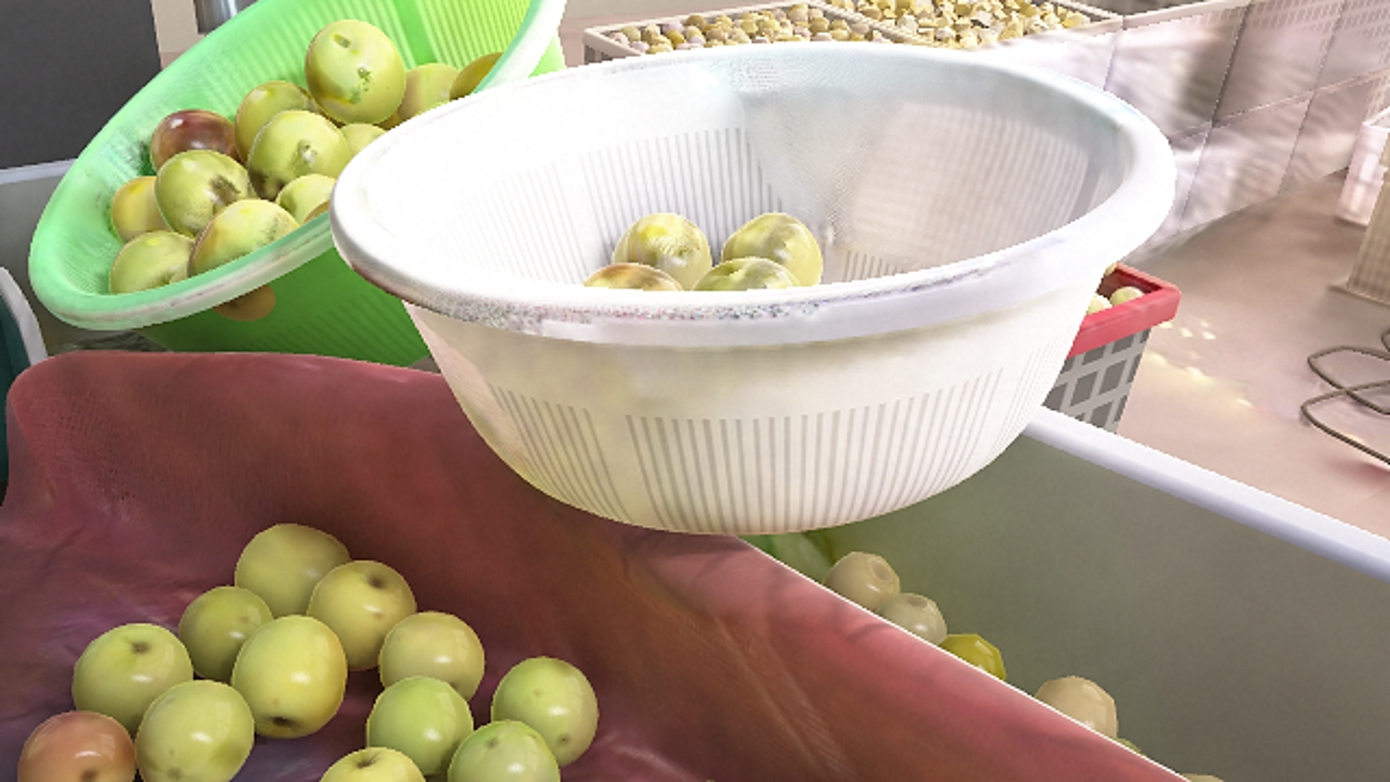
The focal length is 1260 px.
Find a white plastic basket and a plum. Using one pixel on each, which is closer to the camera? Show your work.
White plastic basket: pixel (950, 190), depth ≈ 47.0 cm
Plum: pixel (279, 663), depth ≈ 39.4 cm
Comparison: 39.4 < 47.0
Answer: plum
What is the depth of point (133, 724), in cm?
39.6
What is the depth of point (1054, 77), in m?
0.430
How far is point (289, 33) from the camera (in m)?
0.672
